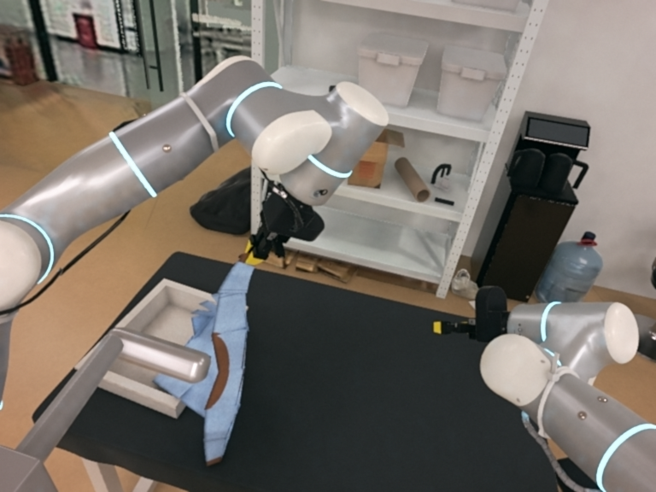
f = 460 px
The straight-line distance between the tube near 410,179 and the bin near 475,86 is 0.57 meters.
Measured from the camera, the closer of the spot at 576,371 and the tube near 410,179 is the spot at 576,371.
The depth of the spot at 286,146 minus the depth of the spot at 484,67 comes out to -1.39 meters.
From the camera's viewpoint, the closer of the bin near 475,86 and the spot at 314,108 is the spot at 314,108.
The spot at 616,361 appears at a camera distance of 0.73 meters.
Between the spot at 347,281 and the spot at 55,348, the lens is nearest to the spot at 55,348.
